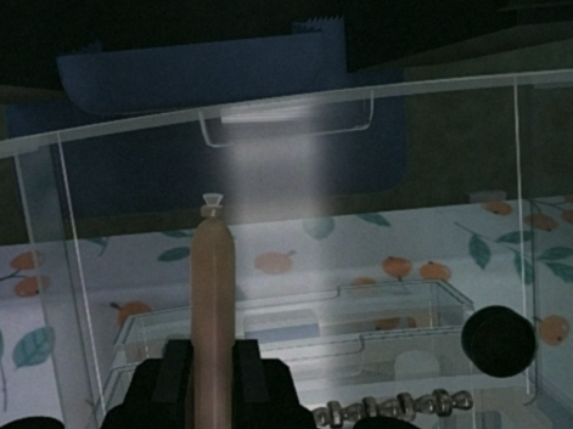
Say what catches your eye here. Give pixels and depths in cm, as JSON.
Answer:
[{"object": "sausage", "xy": [214, 261], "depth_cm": 13.9}, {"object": "black round cap", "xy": [496, 336], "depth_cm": 27.5}]

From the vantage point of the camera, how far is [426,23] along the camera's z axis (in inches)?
22.00

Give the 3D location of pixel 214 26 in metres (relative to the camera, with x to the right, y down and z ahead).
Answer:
(-0.122, -0.316, 1.012)

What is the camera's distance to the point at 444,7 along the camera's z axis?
1.684 feet

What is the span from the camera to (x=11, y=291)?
407mm

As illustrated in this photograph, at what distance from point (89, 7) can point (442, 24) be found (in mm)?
522

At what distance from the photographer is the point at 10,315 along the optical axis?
0.393 metres

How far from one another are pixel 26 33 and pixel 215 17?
519mm

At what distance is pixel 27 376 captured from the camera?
15.80 inches

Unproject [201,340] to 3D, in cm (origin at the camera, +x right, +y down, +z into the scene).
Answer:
(-2.0, 3.0, 14.3)

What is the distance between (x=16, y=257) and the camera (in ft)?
1.441

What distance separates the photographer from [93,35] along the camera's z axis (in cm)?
83.5

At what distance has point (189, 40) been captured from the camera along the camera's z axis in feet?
3.317
